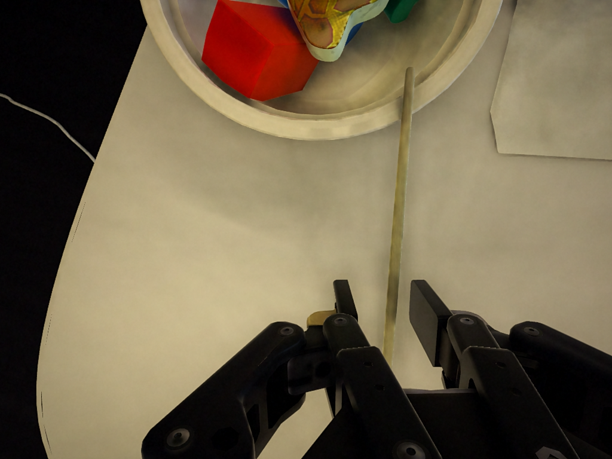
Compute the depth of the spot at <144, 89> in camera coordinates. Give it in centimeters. 21.1 centimeters
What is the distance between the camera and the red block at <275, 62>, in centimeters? 14.7 centimeters
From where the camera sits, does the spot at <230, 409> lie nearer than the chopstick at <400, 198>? yes
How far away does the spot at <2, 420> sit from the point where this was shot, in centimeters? 101.1 centimeters
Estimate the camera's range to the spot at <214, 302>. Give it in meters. 0.209 meters
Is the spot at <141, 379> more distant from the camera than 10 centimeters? yes
